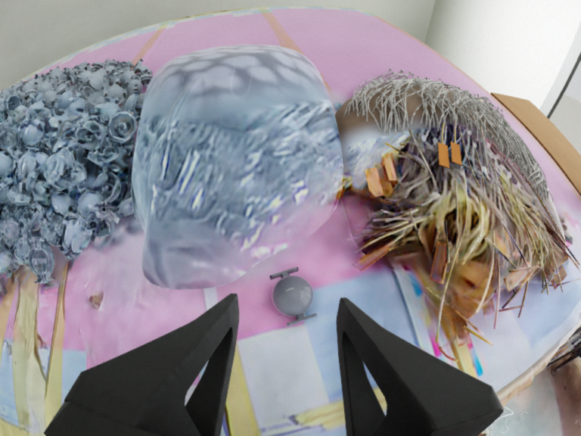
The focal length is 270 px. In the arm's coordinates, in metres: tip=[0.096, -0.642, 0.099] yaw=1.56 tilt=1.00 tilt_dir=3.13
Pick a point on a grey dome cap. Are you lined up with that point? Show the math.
Grey dome cap: at (297, 289)
Spot straight below the gripper: (287, 324)
Gap right in the picture: about 0.005 m
Gap up in the picture: about 0.018 m
Picture right, in the arm's axes = (cos(yaw), sin(yaw)) = (cos(1.56), sin(1.56)) = (0.011, 1.000)
Picture up, in the arm's axes = (-sin(yaw), cos(yaw)) = (-1.000, 0.011)
Move = gap right * picture right + gap up * picture up = 0.005 * (0.011, 1.000) + 0.018 * (-1.000, 0.011) = (-0.018, 0.005) m
New position = tip + move = (0.096, -0.642) + (-0.018, 0.005) = (0.078, -0.637) m
Distance to move = sqrt((-0.018)^2 + 0.005^2) = 0.019 m
Lined up (within 0.02 m)? 0.019 < 0.02, so yes
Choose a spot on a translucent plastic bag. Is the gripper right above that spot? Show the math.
Translucent plastic bag: at (243, 113)
Spot straight below the gripper: (287, 324)
Gap right in the picture: about -0.028 m
Gap up in the picture: about 0.096 m
Picture right, in the arm's axes = (cos(yaw), sin(yaw)) = (cos(1.56), sin(1.56)) = (0.011, 1.000)
Picture up, in the arm's axes = (-sin(yaw), cos(yaw)) = (-1.000, 0.011)
Move = gap right * picture right + gap up * picture up = -0.028 * (0.011, 1.000) + 0.096 * (-1.000, 0.011) = (-0.096, -0.027) m
New position = tip + move = (0.096, -0.642) + (-0.096, -0.027) = (0.000, -0.669) m
Distance to move = sqrt((-0.096)^2 + (-0.027)^2) = 0.100 m
Lined up (within 0.02 m)? 0.100 >= 0.02, so no
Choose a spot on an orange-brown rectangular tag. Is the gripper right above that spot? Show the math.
Orange-brown rectangular tag: at (442, 149)
Spot straight below the gripper: (287, 324)
Gap right in the picture: about 0.113 m
Gap up in the picture: about 0.115 m
Picture right, in the arm's axes = (cos(yaw), sin(yaw)) = (cos(1.56), sin(1.56)) = (0.011, 1.000)
Picture up, in the arm's axes = (-sin(yaw), cos(yaw)) = (-1.000, 0.011)
Move = gap right * picture right + gap up * picture up = 0.113 * (0.011, 1.000) + 0.115 * (-1.000, 0.011) = (-0.114, 0.114) m
New position = tip + move = (0.096, -0.642) + (-0.114, 0.114) = (-0.018, -0.528) m
Distance to move = sqrt((-0.114)^2 + 0.114^2) = 0.161 m
Lined up (within 0.02 m)? 0.161 >= 0.02, so no
